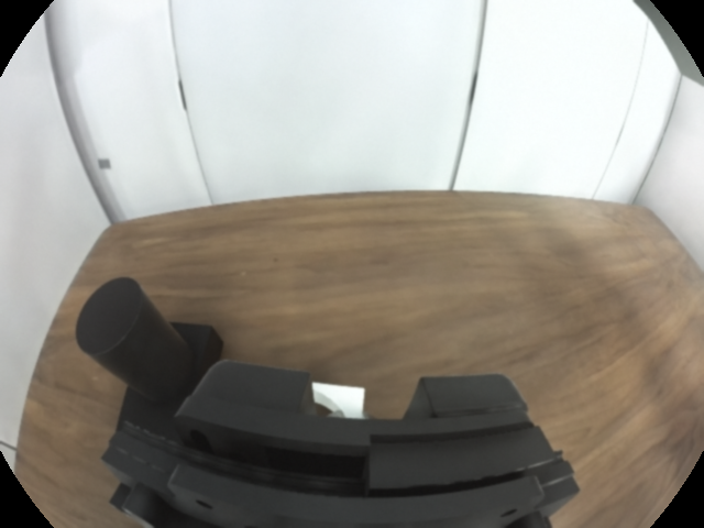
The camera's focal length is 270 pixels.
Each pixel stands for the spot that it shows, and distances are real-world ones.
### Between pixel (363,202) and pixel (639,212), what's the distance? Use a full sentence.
As the crow flies, pixel (363,202) to pixel (639,212) is 78.0 cm.

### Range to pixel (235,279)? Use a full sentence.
Pixel (235,279) sits 26.7 cm from the camera.

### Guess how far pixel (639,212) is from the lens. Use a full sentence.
Seen from the camera, pixel (639,212) lies at a depth of 44.4 cm.

